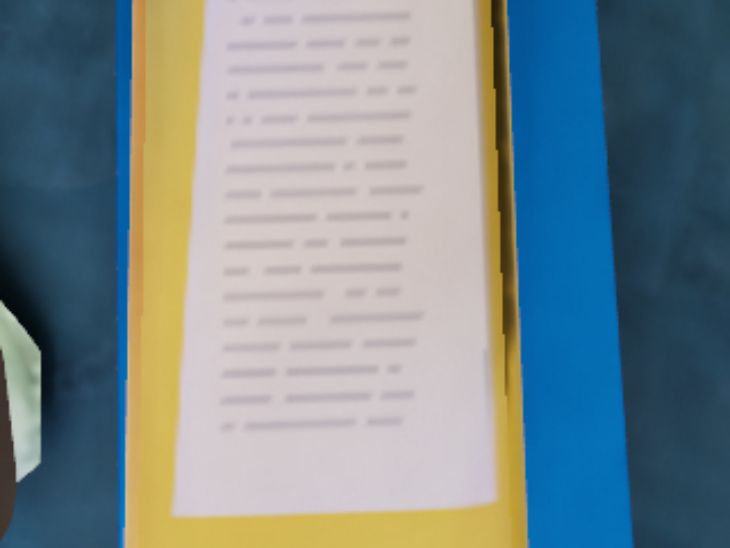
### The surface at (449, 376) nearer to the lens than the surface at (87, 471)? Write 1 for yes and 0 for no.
1

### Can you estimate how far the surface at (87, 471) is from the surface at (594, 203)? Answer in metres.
0.124 m

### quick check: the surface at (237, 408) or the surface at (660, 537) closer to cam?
The surface at (237, 408)

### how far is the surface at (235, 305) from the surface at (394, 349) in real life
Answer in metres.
0.023 m

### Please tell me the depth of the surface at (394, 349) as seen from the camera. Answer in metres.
0.181 m

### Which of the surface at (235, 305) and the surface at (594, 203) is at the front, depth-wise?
The surface at (235, 305)

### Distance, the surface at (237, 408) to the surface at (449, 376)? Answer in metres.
0.029 m

